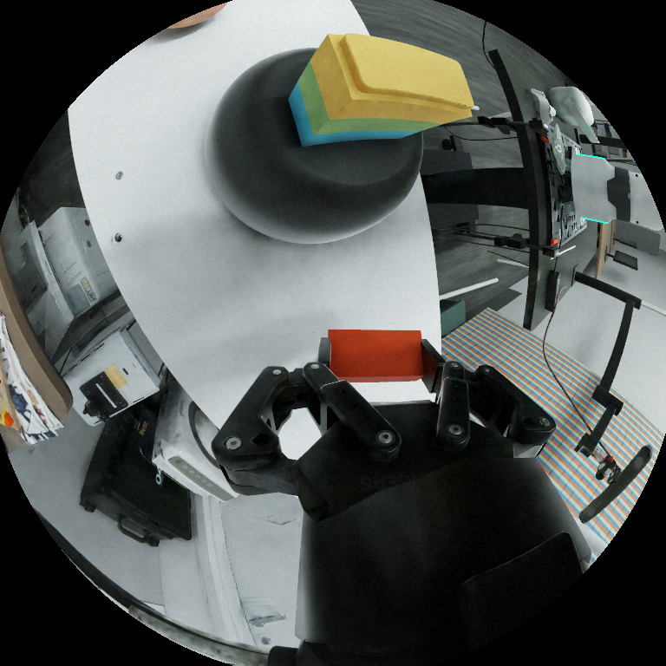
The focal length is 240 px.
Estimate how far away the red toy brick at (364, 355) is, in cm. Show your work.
Real span ≈ 6.0 cm
Edge pixels: (331, 355), (421, 355)
Span in pixels = 421 − 331 = 90 px
Distance = focal length × real span ÷ span in pixels = 240 × 6.0 ÷ 90 = 16.0 cm
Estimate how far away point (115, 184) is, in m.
0.102
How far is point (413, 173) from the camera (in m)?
0.129
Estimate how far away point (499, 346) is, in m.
1.088
